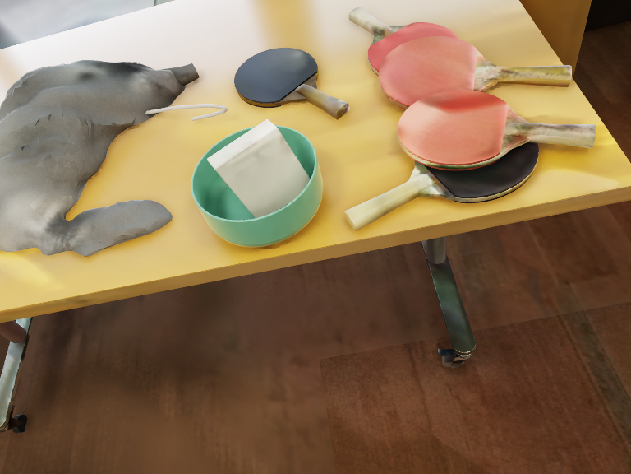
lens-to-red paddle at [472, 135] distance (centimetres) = 72.1
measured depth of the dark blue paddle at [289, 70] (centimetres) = 91.0
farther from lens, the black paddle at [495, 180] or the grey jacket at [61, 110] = grey jacket
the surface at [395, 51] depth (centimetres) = 84.8
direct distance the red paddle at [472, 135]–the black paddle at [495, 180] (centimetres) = 7.4
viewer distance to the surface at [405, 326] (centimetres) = 143.7
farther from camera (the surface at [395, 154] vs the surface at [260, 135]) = surface at [395, 154]
